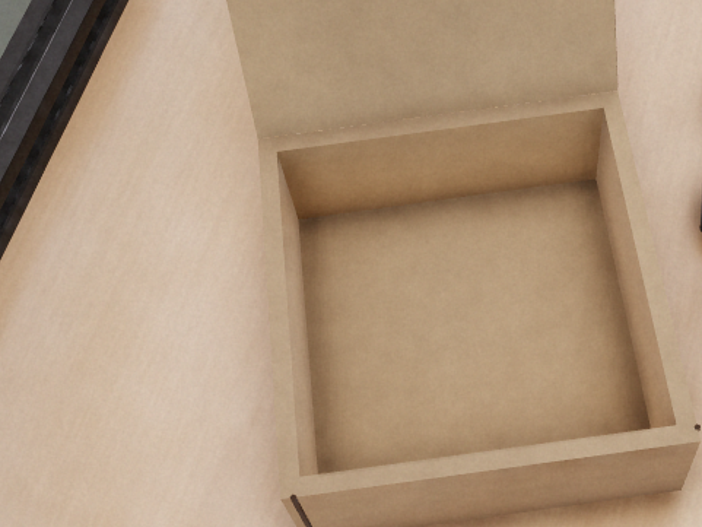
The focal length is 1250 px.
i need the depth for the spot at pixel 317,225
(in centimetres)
I'd say 38.7cm.
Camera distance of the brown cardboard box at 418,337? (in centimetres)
Around 36.5cm.
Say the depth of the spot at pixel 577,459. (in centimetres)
Roughly 30.4cm from the viewpoint.
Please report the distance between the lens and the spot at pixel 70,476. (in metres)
Maybe 0.363m.
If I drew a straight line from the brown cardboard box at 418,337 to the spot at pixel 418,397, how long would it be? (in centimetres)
1.9cm or so.
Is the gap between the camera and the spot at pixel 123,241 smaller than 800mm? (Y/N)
Y.
